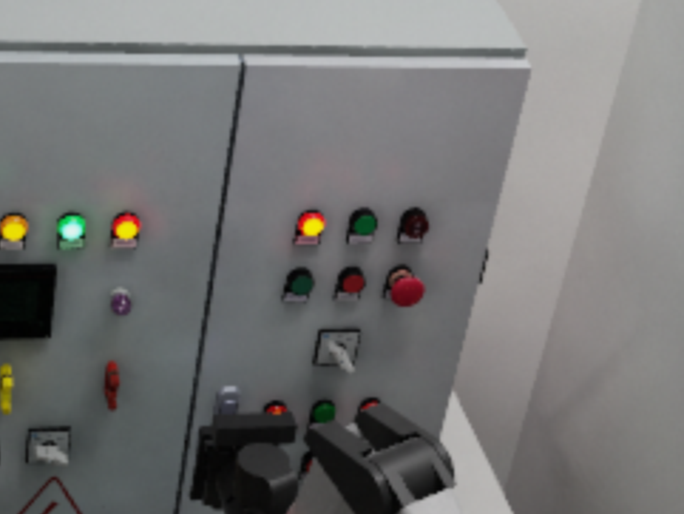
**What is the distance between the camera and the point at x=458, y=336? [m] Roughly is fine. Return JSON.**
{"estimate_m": 2.2}

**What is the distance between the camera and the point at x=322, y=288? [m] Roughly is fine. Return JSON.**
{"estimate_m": 2.1}

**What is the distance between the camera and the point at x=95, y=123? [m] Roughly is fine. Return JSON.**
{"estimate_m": 1.9}

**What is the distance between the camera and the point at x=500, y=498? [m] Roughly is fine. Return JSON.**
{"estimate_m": 2.7}

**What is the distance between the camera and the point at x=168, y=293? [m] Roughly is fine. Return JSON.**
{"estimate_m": 2.1}

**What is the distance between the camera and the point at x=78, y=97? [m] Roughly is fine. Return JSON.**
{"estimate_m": 1.9}

